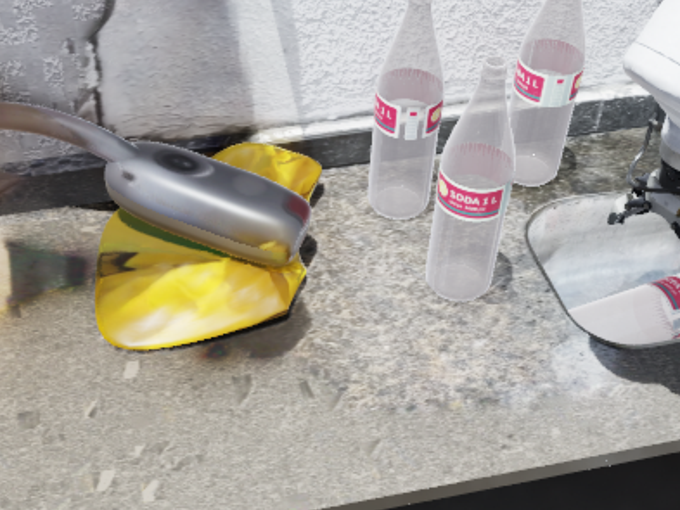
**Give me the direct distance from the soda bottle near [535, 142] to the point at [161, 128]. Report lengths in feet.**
1.6 feet

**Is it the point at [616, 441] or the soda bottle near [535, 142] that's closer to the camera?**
The point at [616, 441]

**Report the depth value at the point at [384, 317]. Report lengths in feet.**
4.2 feet

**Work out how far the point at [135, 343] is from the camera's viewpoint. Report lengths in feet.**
4.0 feet

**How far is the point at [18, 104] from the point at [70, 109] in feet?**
0.2 feet

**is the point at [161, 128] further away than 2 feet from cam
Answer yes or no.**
Yes

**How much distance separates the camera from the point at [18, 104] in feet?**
4.2 feet

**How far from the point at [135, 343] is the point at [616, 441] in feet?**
1.8 feet

